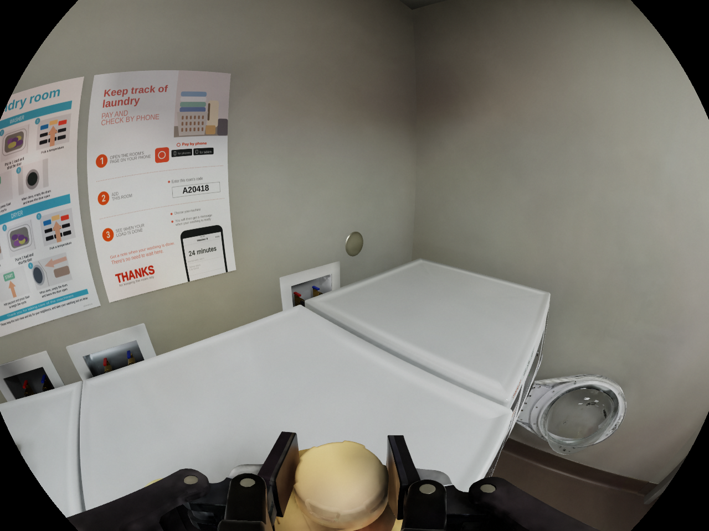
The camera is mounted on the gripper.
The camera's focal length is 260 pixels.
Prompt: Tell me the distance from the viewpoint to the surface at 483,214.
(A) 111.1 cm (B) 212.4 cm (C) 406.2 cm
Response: A

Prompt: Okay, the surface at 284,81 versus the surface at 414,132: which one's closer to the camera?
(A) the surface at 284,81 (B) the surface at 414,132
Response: A

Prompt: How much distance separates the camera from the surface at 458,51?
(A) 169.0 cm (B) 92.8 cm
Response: B

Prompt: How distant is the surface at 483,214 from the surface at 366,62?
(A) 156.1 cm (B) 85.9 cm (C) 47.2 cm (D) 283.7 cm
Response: B

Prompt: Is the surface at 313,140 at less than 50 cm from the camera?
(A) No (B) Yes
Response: A

